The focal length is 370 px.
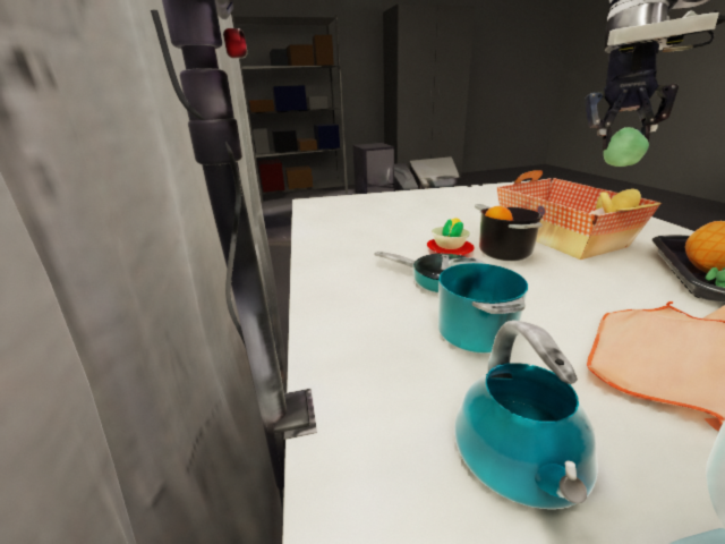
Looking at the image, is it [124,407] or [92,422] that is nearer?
[92,422]

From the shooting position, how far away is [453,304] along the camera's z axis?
18.53 inches

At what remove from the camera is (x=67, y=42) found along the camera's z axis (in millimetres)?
261

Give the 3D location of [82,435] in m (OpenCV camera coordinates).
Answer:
(-0.196, 0.115, 0.259)

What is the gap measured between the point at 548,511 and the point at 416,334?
26.1cm

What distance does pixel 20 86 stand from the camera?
0.758 ft

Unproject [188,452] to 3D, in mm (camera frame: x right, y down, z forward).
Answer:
(-200, 208, 425)

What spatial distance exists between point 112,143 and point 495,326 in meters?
0.44

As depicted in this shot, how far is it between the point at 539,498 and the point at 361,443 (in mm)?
160

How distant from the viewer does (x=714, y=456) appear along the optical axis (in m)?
0.17

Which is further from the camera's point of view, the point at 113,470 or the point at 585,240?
the point at 585,240

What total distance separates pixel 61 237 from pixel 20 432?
12.9 centimetres

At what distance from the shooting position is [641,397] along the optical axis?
0.40 meters

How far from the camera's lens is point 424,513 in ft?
1.00

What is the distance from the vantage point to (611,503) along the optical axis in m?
0.31

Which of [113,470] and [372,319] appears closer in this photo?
[113,470]

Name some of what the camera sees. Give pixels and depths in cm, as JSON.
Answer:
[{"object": "teal kettle", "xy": [497, 422], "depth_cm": 30.9}, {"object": "green plush toy", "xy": [625, 139], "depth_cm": 66.6}, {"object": "black pot", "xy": [506, 236], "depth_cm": 70.8}, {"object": "cream bowl", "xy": [443, 241], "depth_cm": 77.5}, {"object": "teal pot", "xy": [465, 283], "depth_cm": 55.6}]

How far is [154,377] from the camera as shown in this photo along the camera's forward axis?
360mm
